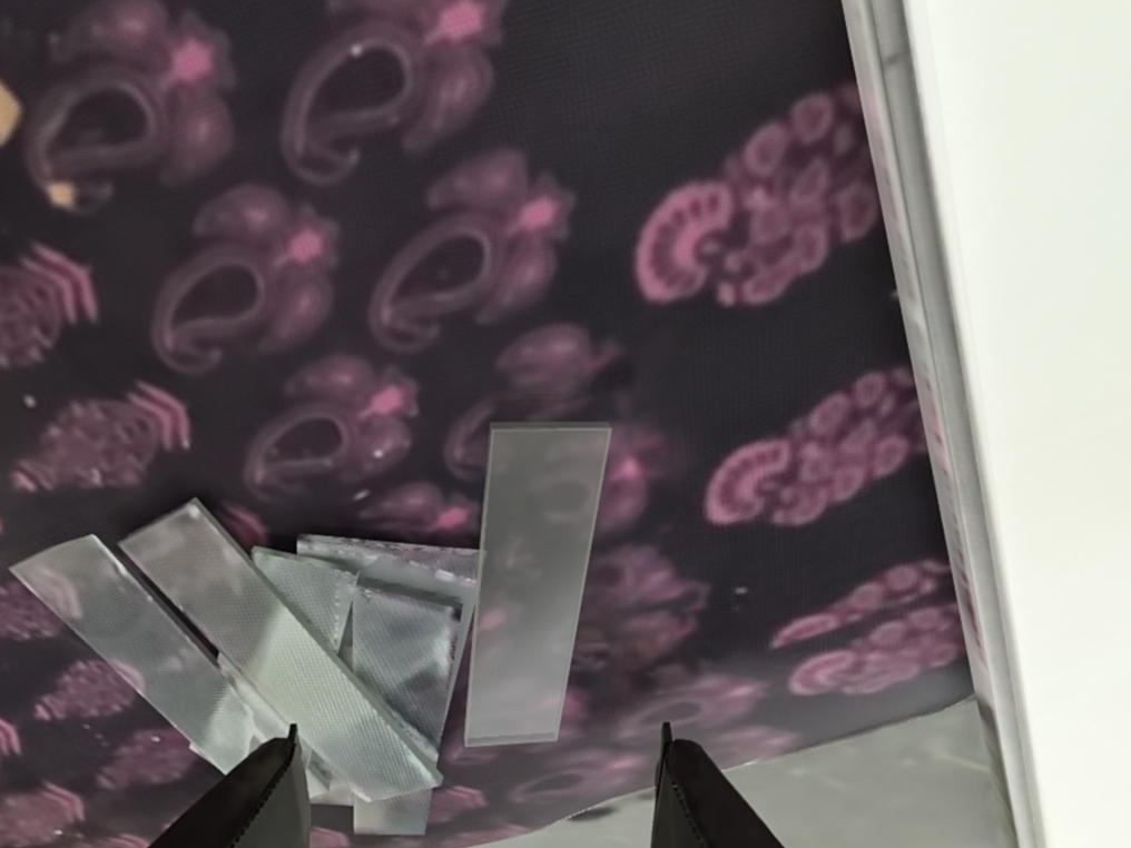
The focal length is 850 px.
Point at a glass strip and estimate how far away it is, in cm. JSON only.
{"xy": [315, 593], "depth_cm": 20.8}
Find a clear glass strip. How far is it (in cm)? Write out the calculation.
Location: (529, 610)
Edge pixels: (477, 579), (583, 588)
Span in the image = √((583 - 477)² + (588 - 579)²) = 106 px
Actual span ≈ 2.7 cm
Depth = focal length · actual span / span in the image = 850 · 2.7 / 106 = 21.7 cm
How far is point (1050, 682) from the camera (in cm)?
22.1
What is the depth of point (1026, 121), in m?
0.133
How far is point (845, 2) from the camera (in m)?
0.142
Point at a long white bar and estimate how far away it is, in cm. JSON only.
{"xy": [1050, 291], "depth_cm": 15.2}
